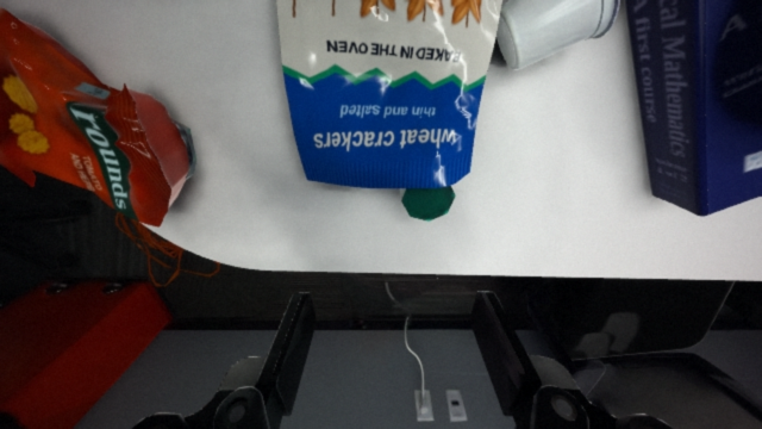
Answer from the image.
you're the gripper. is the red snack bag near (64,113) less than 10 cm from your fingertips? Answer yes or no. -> no
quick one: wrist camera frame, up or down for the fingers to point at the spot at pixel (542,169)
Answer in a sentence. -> In my own camera frame, to point at the spot at pixel (542,169) I have to go up.
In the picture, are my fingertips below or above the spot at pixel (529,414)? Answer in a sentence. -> In the picture, the fingertips are above the spot at pixel (529,414).
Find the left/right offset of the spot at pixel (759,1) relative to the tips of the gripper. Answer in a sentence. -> Compared with the fingertips, the spot at pixel (759,1) sits off to the side by 18.7 cm to the right.
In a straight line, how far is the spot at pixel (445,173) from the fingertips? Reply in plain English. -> Distance from the fingertips to the spot at pixel (445,173): 8.5 cm.
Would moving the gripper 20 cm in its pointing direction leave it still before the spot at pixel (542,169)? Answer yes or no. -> no
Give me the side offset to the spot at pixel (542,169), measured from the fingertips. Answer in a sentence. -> In the left-right direction, the spot at pixel (542,169) is displaced from the claw by 13.6 cm to the right.
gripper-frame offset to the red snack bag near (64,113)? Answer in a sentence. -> Using the gripper's own axes, the move from the fingertips to the red snack bag near (64,113) is 21.3 cm to the left, 6.6 cm up and 8.9 cm forward.
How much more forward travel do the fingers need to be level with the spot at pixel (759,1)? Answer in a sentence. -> The forward offset of the spot at pixel (759,1) from the gripper's fingertips along the approach axis is 7.9 cm.
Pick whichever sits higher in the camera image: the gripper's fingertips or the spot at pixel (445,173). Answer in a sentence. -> The spot at pixel (445,173) is higher in the camera image.
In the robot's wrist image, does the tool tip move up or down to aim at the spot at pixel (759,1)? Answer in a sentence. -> To point right at the spot at pixel (759,1), the image-frame shift for the gripper is up.
